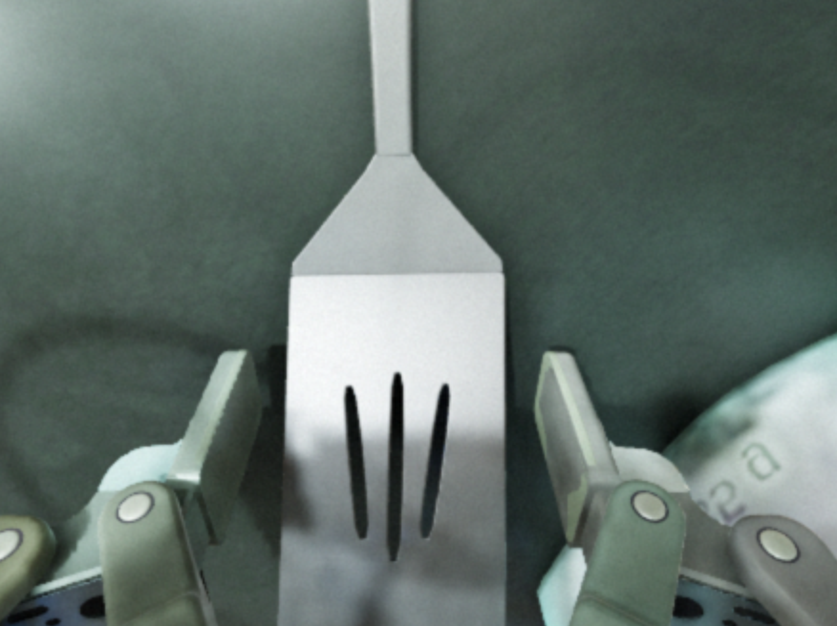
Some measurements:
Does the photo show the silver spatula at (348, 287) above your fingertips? Yes.
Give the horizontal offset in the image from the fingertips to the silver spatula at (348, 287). About 1.2cm left.
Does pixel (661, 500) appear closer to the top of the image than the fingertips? No.
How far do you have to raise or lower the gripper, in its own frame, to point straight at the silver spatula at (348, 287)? Move the gripper 1.8cm up.
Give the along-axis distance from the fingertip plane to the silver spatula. 0.6cm more.
